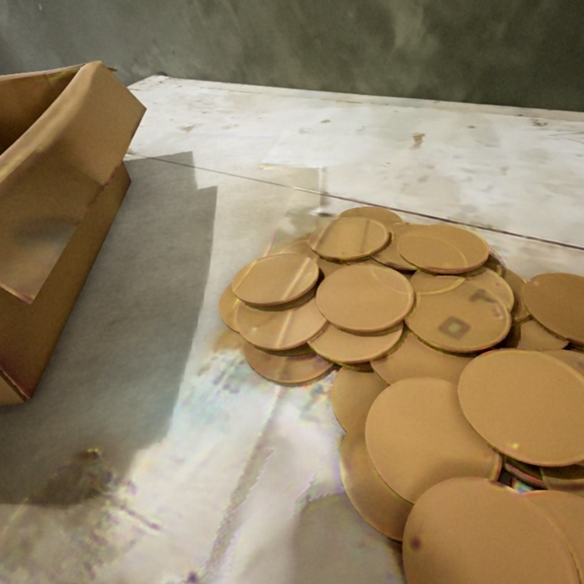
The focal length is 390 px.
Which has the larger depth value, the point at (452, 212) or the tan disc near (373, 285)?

Of the point at (452, 212) and the tan disc near (373, 285), the camera is farther from the point at (452, 212).

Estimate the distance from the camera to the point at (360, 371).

From the viewpoint of this photo, the point at (360, 371) is 20.8 centimeters away.

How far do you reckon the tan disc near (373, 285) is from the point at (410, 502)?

In the real scene, the tan disc near (373, 285) and the point at (410, 502) are separated by 11.8 centimeters, point to point.

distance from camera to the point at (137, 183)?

Looking through the camera, the point at (137, 183) is about 39.3 centimeters away.

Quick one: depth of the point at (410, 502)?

The point at (410, 502) lies at roughly 15.8 centimeters from the camera.

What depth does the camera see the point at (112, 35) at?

The camera sees the point at (112, 35) at a depth of 68.9 centimeters.

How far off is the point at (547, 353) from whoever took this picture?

The camera is separated from the point at (547, 353) by 18.9 centimeters.

